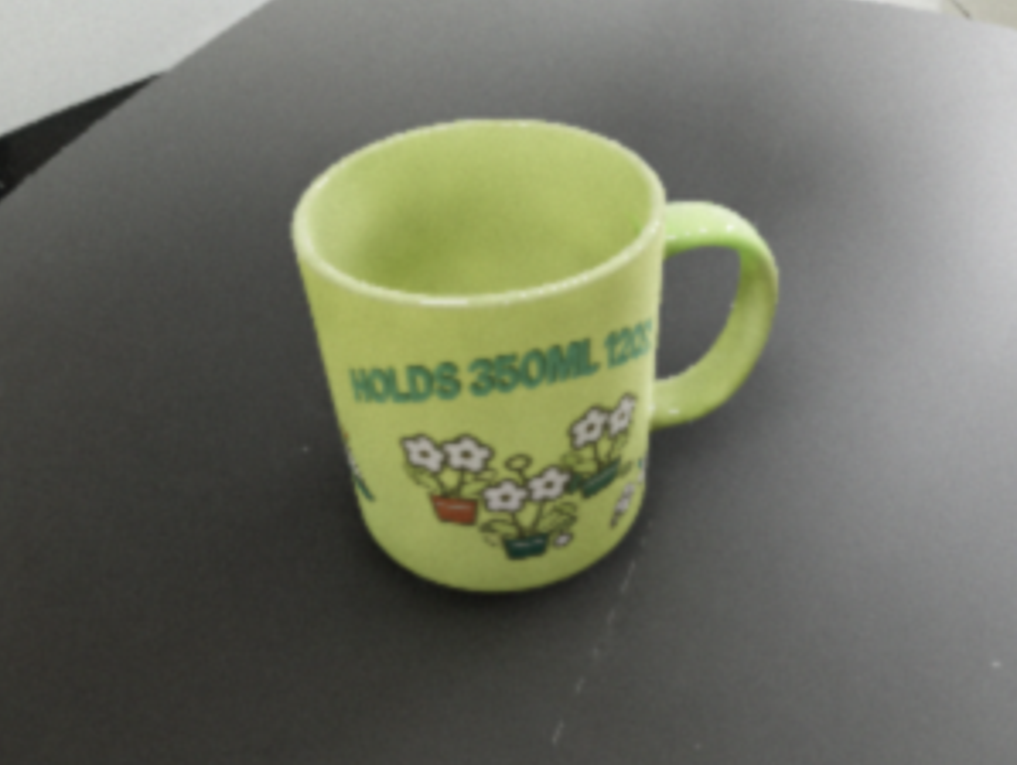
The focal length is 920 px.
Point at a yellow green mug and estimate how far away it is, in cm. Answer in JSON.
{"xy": [459, 414], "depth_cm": 19.6}
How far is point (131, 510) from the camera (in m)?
0.277
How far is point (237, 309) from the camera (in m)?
0.345
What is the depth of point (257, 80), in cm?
51.5
